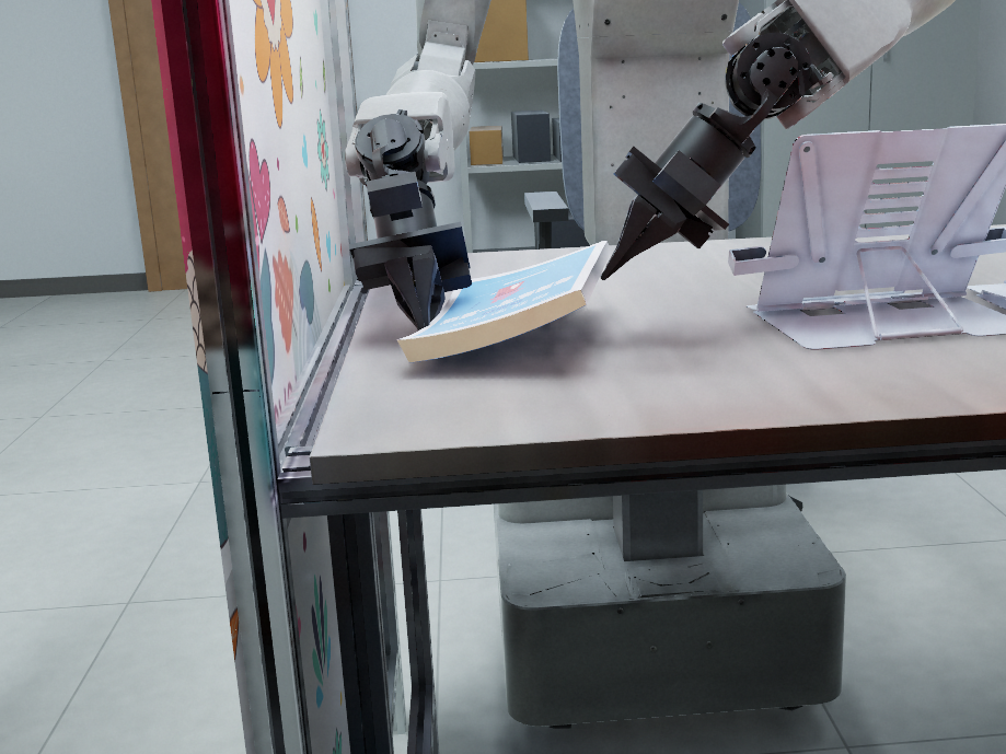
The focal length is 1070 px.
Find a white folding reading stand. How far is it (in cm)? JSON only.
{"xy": [960, 229], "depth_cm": 97.9}
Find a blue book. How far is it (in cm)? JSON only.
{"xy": [569, 275], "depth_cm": 91.7}
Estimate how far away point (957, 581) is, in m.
2.018
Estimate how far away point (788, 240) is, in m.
0.957
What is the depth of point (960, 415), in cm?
73.0
